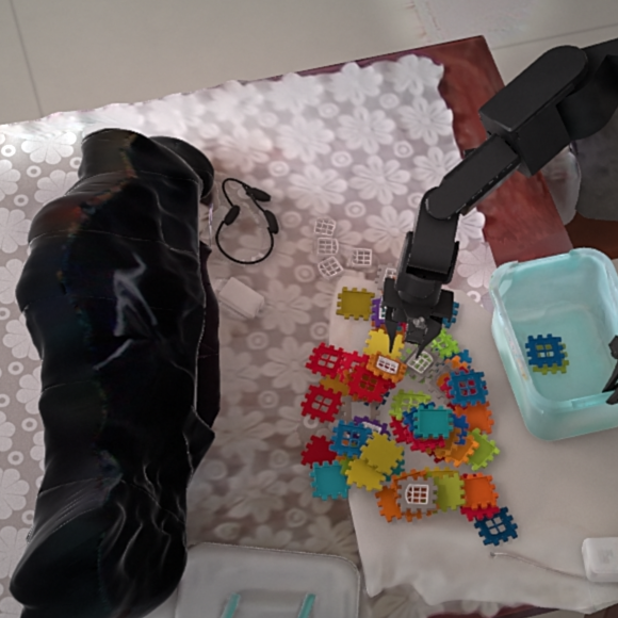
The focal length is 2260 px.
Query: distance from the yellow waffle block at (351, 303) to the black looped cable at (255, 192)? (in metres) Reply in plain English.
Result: Around 0.24 metres, point to point.
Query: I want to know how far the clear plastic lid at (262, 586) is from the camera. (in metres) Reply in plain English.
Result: 3.10 metres, roughly.
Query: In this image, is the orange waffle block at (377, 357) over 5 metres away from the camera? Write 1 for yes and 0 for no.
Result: 0
